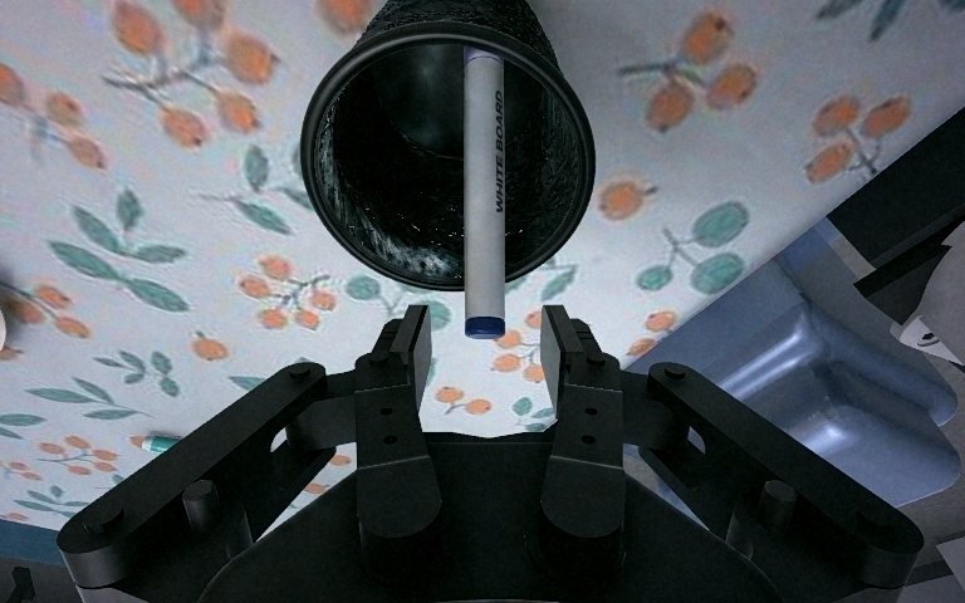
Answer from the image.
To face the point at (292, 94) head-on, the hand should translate 0.092m to the left and 0.078m up.
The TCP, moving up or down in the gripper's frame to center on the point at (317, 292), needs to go 0.040m down.
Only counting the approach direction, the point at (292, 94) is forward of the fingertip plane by 0.100m.
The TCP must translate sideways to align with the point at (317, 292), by 0.110m to the left.
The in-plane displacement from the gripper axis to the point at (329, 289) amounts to 0.101m to the left and 0.038m down.
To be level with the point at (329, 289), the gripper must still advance 0.147m.
